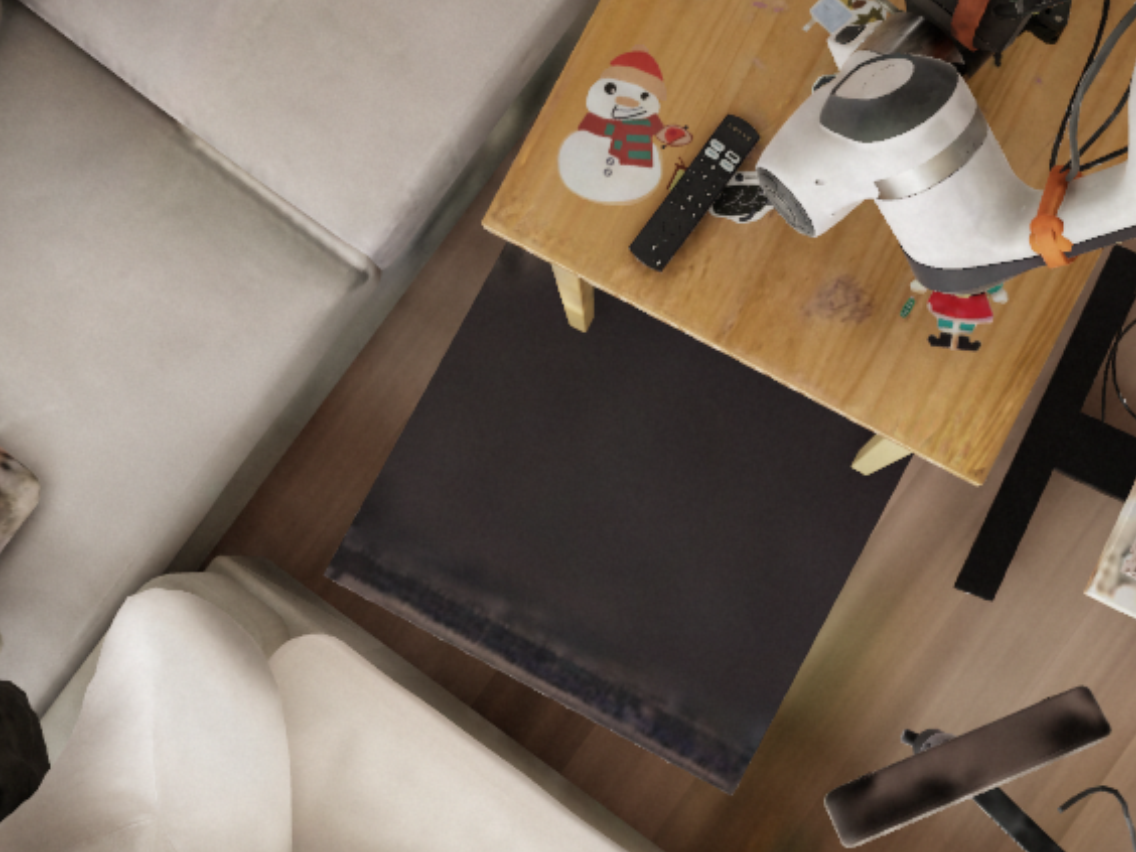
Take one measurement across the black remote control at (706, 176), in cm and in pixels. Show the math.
Actual size: about 15.7 cm
Opposite edges: (642, 263), (747, 122)
Size in the image = sqrt((747 - 642)^2 + (263 - 122)^2) = 176 px
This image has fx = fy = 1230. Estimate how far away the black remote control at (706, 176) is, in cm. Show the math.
Depth = focal length * actual size / size in the image = 1230 * 15.7 / 176 = 109.7 cm
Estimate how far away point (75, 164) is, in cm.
161.2
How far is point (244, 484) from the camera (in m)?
1.855
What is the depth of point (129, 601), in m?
1.442
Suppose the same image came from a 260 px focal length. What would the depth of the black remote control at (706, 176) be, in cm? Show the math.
Depth = focal length * actual size / size in the image = 260 * 15.7 / 176 = 23.2 cm
